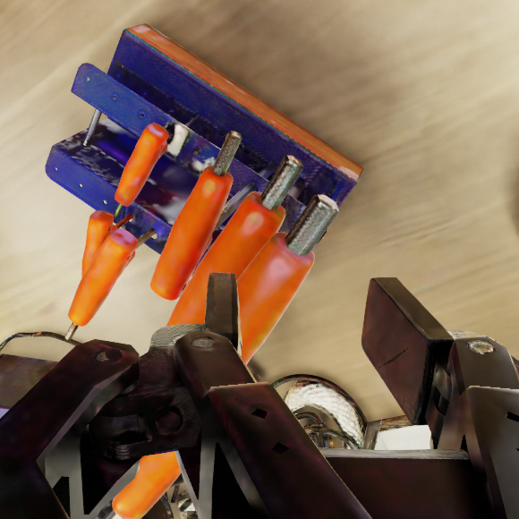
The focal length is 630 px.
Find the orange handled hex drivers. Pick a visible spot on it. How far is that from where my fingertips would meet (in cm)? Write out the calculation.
Where the fingertips would meet: pixel (299, 305), depth: about 17.2 cm
Orange handled hex drivers: pixel (259, 307), depth: about 23.7 cm
Forward = object depth - fingertip depth = 23.7 - 17.2 = 6.5 cm
Right of the fingertips: about -0.5 cm
Down from the fingertips: about 0.4 cm
Total distance = sqrt(forward^2 + right^2 + down^2) = sqrt(6.5^2 + (-0.5)^2 + 0.4^2) = 6.5 cm
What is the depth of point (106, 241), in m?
0.367
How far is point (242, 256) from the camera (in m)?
0.259
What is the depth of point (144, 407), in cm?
11.9
